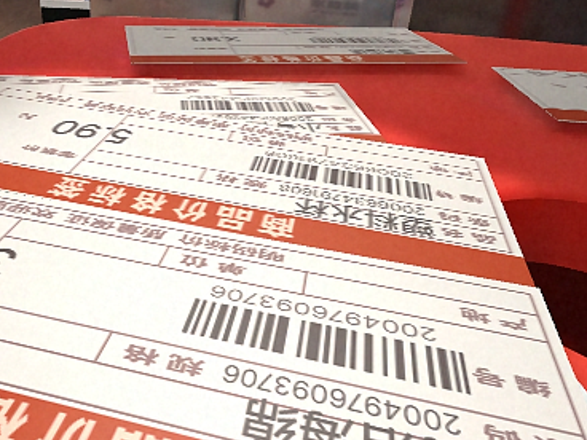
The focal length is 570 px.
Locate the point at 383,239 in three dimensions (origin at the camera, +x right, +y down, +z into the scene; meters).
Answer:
(0.011, 0.002, 0.078)

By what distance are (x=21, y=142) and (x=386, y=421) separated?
0.230ft

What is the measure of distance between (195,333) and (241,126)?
0.180 feet

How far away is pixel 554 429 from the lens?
0.055 meters

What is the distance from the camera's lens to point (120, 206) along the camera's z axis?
2.99 inches

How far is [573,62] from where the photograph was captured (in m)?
0.187

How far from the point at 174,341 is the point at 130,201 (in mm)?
28

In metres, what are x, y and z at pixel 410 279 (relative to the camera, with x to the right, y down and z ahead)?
(0.013, 0.007, 0.071)

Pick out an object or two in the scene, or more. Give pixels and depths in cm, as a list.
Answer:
- white label [326,391]: 5.4 cm

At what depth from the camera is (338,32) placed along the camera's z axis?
7.14 inches

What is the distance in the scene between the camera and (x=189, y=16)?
4.321ft

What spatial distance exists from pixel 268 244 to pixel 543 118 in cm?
9.4

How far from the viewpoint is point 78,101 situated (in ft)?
0.346

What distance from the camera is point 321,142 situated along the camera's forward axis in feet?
0.337

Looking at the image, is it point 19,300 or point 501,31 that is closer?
point 19,300

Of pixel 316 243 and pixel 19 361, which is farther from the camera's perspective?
pixel 316 243

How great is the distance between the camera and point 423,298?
0.068 metres

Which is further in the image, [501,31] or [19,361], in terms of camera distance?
[501,31]
